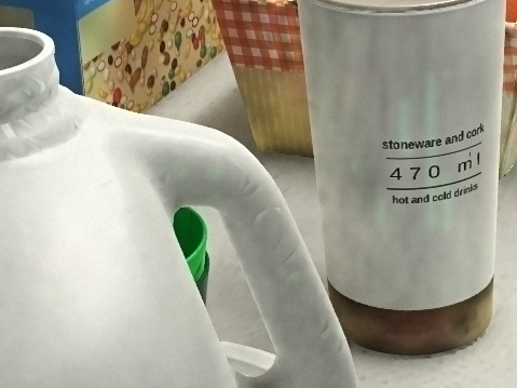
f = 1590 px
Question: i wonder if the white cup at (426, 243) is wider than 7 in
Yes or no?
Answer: No

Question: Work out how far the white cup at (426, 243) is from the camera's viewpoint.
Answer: Approx. 26.1 in

